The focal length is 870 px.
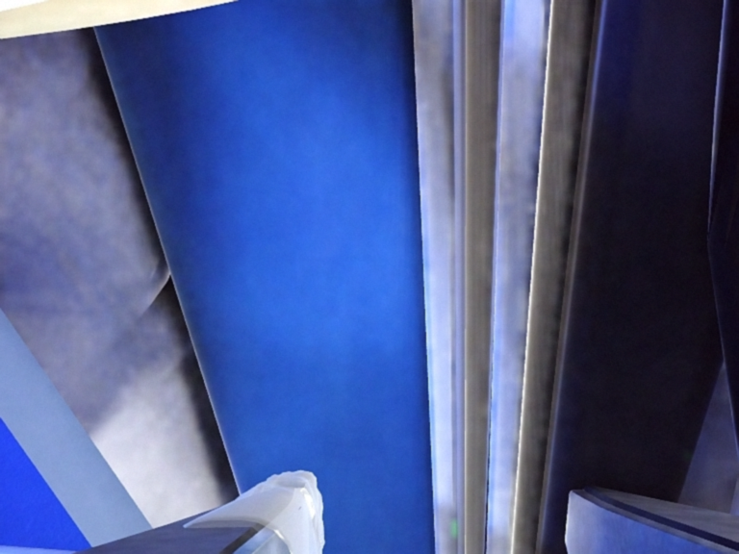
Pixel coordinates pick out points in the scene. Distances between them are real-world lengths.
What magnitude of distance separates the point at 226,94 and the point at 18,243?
32 millimetres

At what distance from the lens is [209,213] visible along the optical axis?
12.1 cm

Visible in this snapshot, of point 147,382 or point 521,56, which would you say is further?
point 147,382

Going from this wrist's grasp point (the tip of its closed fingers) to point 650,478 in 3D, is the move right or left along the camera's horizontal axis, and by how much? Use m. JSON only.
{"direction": "right", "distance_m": 0.028}

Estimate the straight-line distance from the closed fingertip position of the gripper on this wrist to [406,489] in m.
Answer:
0.040

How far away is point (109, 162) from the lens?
116mm

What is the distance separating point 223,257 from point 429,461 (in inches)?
2.18

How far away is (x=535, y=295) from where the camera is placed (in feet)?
0.353

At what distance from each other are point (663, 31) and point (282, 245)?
0.211ft

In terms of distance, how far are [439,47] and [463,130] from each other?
2.7 cm

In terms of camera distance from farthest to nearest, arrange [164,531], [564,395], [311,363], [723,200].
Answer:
[311,363] > [564,395] > [164,531] > [723,200]

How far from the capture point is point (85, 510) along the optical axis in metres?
0.184

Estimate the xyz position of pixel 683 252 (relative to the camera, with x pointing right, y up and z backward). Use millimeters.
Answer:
(32, 3, -89)

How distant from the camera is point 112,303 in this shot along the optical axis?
127 millimetres

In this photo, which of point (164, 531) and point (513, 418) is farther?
point (513, 418)

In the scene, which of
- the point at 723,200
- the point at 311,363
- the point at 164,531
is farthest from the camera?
the point at 311,363

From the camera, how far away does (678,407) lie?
0.106m

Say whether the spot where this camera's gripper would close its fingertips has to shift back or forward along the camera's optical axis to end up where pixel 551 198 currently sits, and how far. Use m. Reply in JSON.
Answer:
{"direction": "back", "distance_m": 0.024}

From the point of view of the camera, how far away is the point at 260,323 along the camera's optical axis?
135 mm

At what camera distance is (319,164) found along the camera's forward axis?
0.370 ft

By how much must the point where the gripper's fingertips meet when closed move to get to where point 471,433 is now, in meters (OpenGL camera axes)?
(0.008, 0.005, -0.032)

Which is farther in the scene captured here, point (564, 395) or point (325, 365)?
point (325, 365)

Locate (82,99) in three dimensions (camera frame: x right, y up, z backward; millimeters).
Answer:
(-37, 23, -111)

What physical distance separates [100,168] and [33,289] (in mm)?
18

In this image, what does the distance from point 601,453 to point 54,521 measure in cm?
20.7

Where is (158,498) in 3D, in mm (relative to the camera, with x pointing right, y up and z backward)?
(-39, -41, -161)

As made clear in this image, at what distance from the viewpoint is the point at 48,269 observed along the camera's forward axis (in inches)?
4.53
